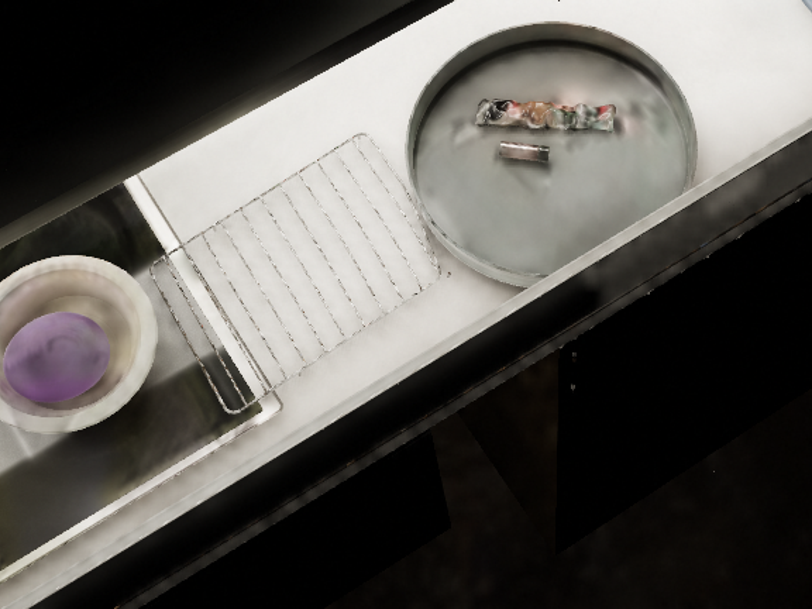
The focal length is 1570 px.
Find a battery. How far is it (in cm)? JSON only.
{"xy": [516, 151], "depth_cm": 139.8}
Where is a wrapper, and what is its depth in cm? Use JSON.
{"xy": [499, 113], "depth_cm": 142.2}
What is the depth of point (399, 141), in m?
1.43
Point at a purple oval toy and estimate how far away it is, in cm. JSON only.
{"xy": [79, 360], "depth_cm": 127.7}
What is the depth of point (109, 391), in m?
1.31
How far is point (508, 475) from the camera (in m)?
2.04
